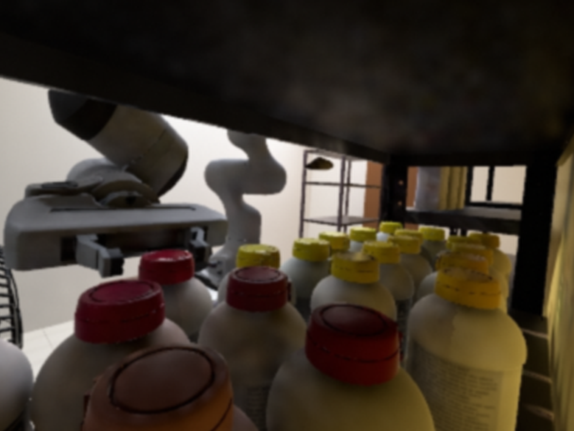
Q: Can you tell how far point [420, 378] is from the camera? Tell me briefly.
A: Somewhere near 225 mm.
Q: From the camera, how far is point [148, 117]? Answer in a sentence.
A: I'd estimate 361 mm.
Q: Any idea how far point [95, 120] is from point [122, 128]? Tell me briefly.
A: 28 mm or so.
